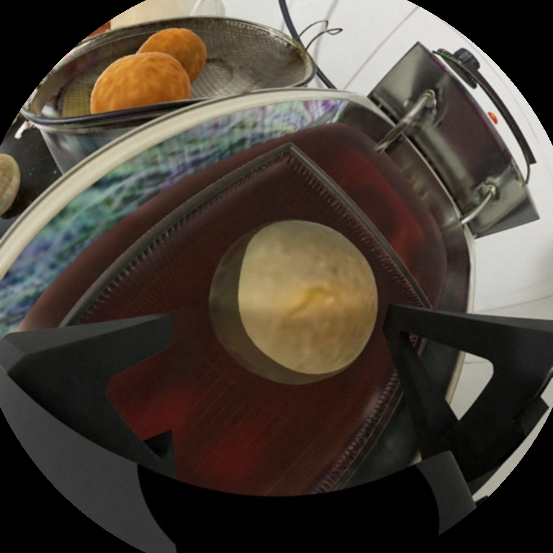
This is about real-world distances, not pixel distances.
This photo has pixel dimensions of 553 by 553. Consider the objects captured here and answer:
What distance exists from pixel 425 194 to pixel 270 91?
0.504 feet

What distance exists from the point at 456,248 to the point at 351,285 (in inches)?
5.81

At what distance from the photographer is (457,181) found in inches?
4.93

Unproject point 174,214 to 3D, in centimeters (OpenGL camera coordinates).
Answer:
(-3.1, 1.9, -5.8)

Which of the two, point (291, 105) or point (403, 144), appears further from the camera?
point (403, 144)

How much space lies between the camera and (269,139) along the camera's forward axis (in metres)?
0.094

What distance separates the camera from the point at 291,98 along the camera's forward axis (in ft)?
0.250

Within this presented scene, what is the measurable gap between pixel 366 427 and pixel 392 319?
5.2 cm

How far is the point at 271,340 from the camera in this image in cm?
6.7

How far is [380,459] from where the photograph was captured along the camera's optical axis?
2.54 inches

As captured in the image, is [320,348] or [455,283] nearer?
[320,348]

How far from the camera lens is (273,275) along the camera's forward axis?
69 mm

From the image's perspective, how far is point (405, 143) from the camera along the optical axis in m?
0.129

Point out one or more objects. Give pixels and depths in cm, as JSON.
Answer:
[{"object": "steel mesh strainer", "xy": [239, 57], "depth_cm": 14.5}, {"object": "wire frying basket", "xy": [150, 235], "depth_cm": 5.4}]

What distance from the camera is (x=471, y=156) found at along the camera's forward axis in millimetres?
100

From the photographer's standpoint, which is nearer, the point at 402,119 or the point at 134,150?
the point at 134,150

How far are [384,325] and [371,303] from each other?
0.073 ft

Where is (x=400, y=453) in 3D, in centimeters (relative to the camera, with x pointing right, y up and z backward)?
(5.7, -8.2, -6.0)
